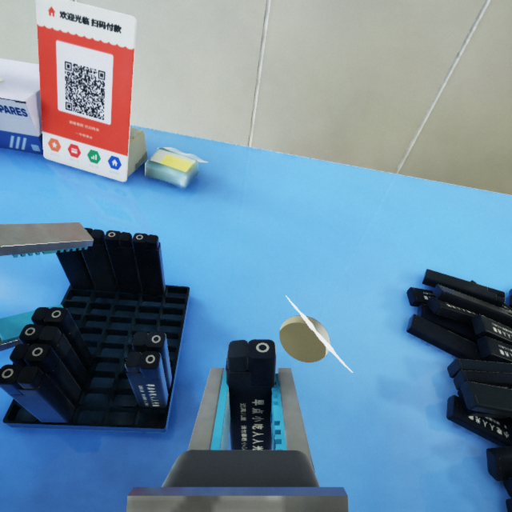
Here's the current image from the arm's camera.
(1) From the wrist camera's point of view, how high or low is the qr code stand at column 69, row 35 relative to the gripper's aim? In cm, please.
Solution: 24.9 up
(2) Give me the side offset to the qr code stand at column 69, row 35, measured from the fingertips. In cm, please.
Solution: 21.0 to the left
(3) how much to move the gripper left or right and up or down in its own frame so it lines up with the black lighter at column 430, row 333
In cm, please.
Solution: 17.3 to the right / 5.5 down
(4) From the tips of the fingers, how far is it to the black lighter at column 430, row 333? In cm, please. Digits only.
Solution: 24.2
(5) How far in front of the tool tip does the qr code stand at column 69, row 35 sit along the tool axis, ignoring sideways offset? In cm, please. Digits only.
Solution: 28.9
